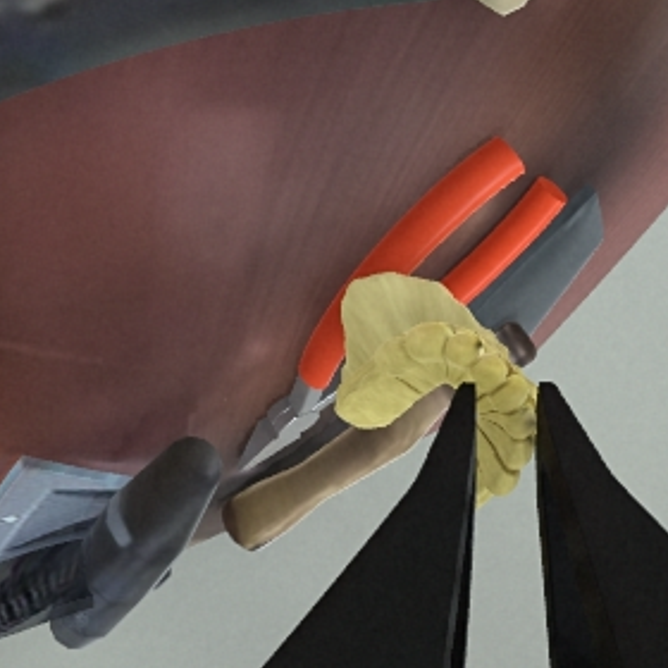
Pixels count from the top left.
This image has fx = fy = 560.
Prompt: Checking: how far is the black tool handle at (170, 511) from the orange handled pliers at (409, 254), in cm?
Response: Just about 8.8 centimeters.

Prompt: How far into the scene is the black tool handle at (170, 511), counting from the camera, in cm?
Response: Roughly 13.7 centimeters from the viewpoint.

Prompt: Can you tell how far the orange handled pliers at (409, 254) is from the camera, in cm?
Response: Roughly 12.4 centimeters from the viewpoint.

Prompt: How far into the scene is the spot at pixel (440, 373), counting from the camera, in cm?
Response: I'd estimate 12.1 centimeters.

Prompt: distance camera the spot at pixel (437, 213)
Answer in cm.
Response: The spot at pixel (437, 213) sits about 11.9 centimeters away.

